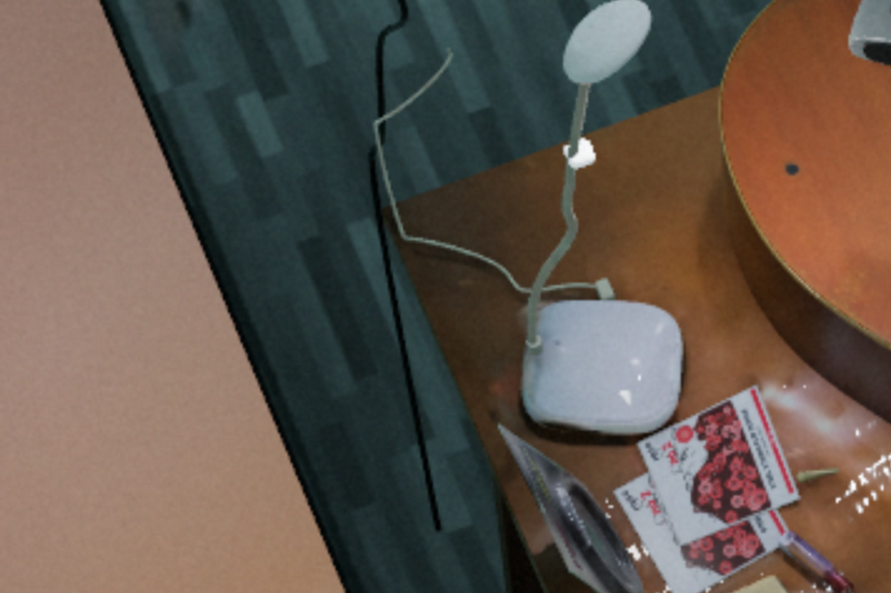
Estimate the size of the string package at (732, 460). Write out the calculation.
Actual size ~ 9.0 cm
Edge pixels: (658, 490), (778, 442)
Apparent size = sqrt((778 - 658)**2 + (490 - 442)**2) = 129 px
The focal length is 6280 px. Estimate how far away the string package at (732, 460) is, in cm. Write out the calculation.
Depth = focal length * actual size / apparent size = 6280 * 9.0 / 129 = 438.1 cm
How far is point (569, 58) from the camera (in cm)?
401.3
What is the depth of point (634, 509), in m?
4.299
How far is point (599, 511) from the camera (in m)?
4.253
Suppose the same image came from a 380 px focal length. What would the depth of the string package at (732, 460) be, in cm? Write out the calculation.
Depth = focal length * actual size / apparent size = 380 * 9.0 / 129 = 26.5 cm
